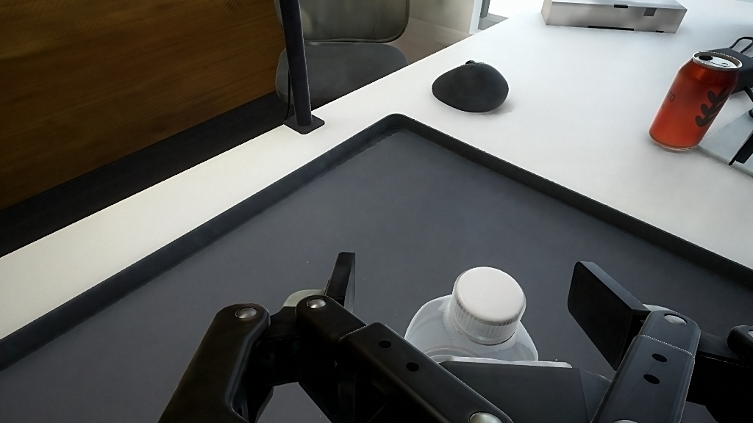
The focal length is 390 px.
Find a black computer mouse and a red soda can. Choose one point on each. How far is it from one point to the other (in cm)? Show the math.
Black computer mouse: pixel (470, 84), depth ≈ 63.2 cm
Red soda can: pixel (719, 71), depth ≈ 49.7 cm
Difference across the image ≈ 28.3 cm
Depth difference = 63.2 − 49.7 = 13.5 cm
Total distance = √(difference across the image² + depth difference²) = √(28.3² + 13.5²) = 31.4 cm
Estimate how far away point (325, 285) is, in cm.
39.2
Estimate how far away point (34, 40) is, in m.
1.40
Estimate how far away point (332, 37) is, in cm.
160.5
